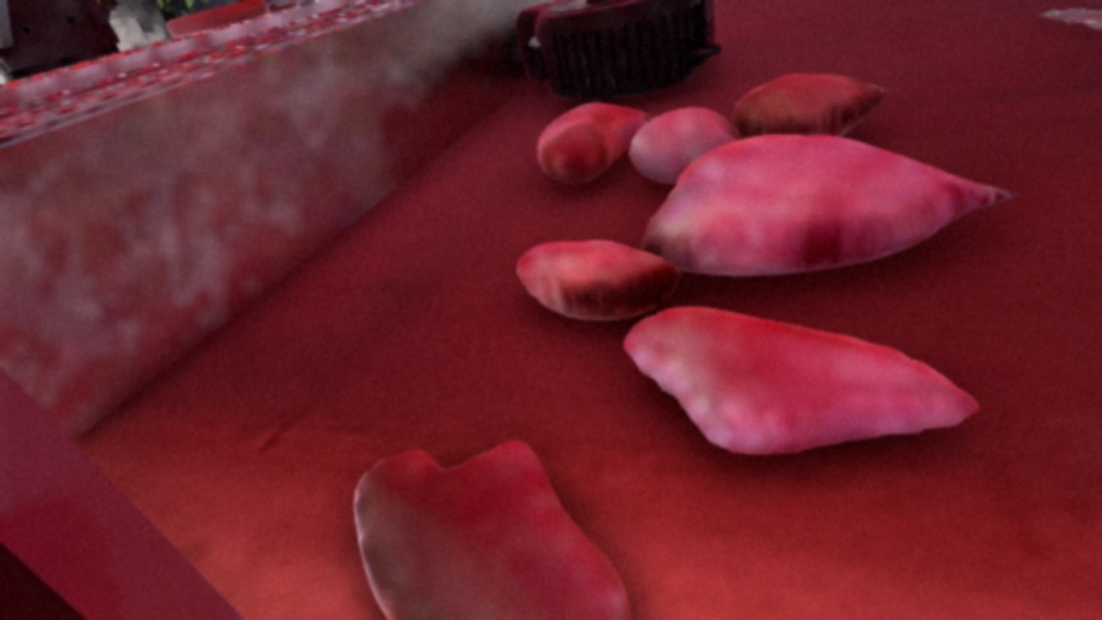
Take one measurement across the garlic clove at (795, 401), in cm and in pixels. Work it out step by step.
Physical span ≈ 1.4 cm
Edges: (785, 452), (811, 328)
Span in pixels = √((811 - 785)² + (452 - 328)²) = 127 px
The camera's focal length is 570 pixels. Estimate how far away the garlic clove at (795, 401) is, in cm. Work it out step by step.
Distance = focal length · physical span / span in pixels = 570 · 1.4 / 127 = 6.3 cm
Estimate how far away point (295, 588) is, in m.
0.065
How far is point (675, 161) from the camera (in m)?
0.127
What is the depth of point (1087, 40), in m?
0.157
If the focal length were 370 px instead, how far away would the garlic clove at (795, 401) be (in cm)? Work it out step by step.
Distance = focal length · physical span / span in pixels = 370 · 1.4 / 127 = 4.1 cm
